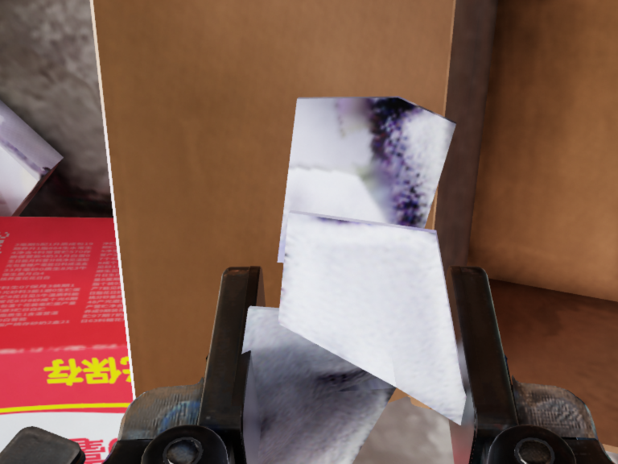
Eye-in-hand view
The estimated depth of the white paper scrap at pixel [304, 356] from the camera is 0.14 metres.
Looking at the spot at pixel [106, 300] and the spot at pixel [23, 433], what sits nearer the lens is the spot at pixel [23, 433].
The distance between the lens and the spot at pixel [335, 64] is 0.23 metres.
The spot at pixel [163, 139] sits 0.22 metres from the camera.
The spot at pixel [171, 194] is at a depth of 0.23 metres.
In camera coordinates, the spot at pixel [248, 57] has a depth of 0.22 metres.
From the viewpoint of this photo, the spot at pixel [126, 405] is 0.51 metres away.
